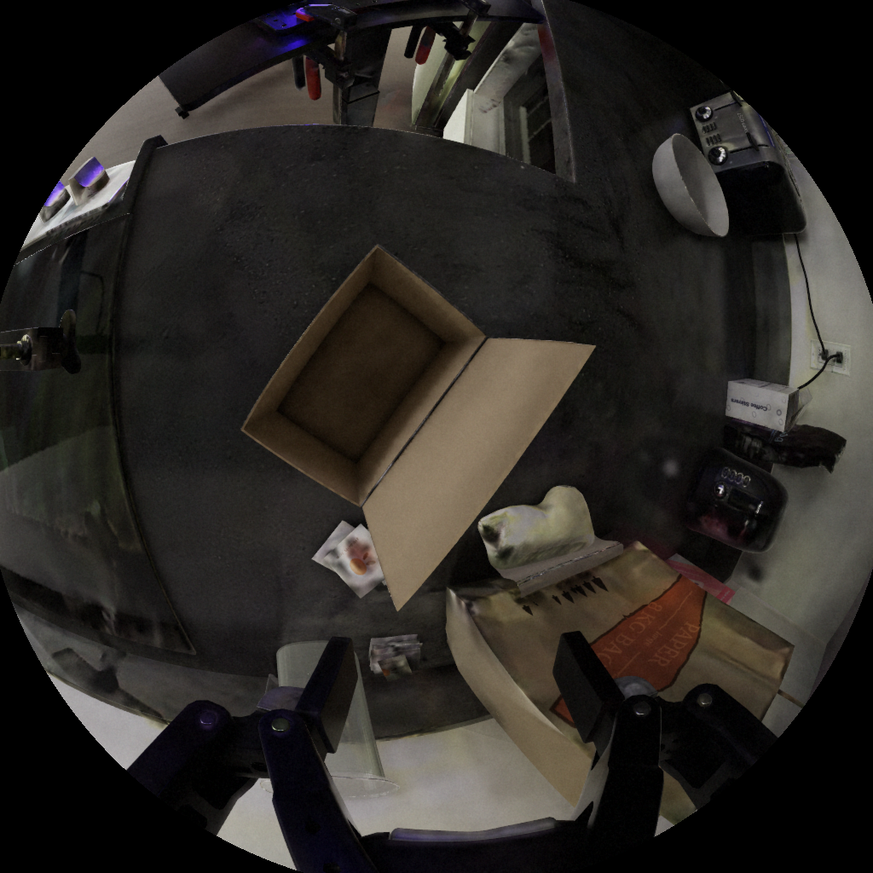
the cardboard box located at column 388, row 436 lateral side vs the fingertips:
left
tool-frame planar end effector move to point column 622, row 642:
right by 0.154 m and down by 0.106 m
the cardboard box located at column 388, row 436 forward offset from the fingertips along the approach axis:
0.131 m
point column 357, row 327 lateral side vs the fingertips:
left
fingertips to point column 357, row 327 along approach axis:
0.142 m
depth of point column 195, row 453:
0.220 m
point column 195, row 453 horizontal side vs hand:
left
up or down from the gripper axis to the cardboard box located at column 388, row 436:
up
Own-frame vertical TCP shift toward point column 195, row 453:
up
